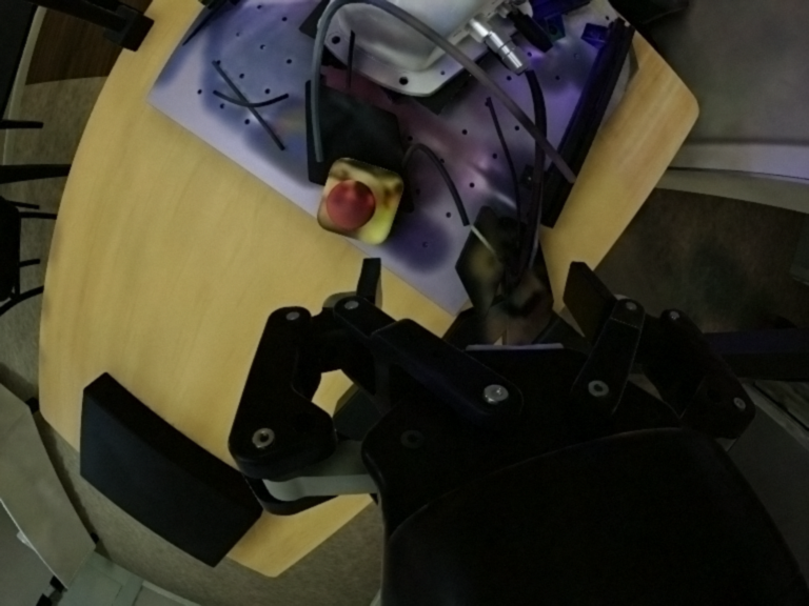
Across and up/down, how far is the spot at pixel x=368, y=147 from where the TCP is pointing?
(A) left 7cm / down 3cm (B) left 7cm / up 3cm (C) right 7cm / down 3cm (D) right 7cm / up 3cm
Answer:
B
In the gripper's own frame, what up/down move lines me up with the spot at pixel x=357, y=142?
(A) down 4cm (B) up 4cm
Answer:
B
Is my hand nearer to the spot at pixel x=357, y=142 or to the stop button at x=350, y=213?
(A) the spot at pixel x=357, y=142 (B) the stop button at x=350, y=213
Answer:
B
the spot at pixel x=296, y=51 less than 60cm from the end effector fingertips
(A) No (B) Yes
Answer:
B
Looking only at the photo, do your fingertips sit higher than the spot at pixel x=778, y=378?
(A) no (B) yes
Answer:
B
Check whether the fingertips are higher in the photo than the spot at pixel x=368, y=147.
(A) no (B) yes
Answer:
A
